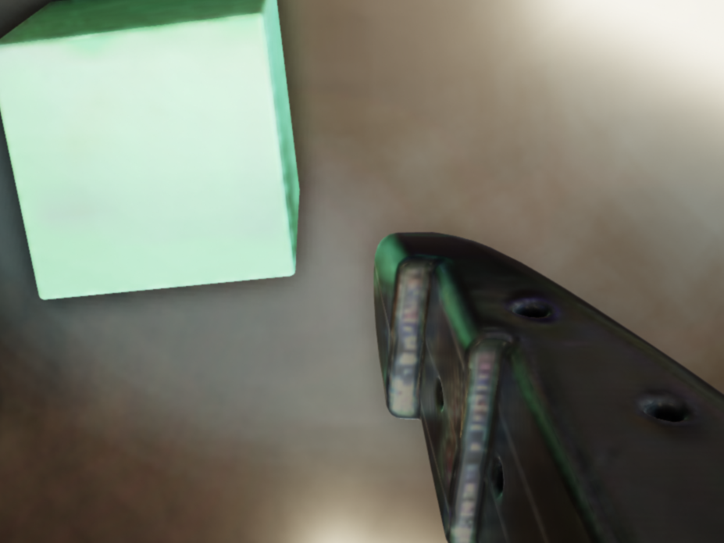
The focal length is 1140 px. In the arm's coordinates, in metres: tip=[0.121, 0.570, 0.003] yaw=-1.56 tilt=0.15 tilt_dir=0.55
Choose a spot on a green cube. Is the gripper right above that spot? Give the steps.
Green cube: pixel (194, 109)
Spot straight below the gripper: (190, 220)
Error right in the picture ≈ 0.001 m
Error up in the picture ≈ 0.009 m
Picture right, in the arm's axes = (cos(yaw), sin(yaw)) = (cos(-1.56), sin(-1.56)) = (0.011, -1.000)
Picture up, in the arm's axes = (-sin(yaw), cos(yaw)) = (1.000, 0.011)
Move = error right * picture right + error up * picture up = 0.001 * (0.011, -1.000) + 0.009 * (1.000, 0.011) = (0.009, -0.001) m
Goal = tip + move = (0.121, 0.570) + (0.009, -0.001) = (0.130, 0.569) m
Distance to move = sqrt(0.009^2 + (-0.001)^2) = 0.009 m
Lined up (within 0.02 m)? 0.009 < 0.02, so yes
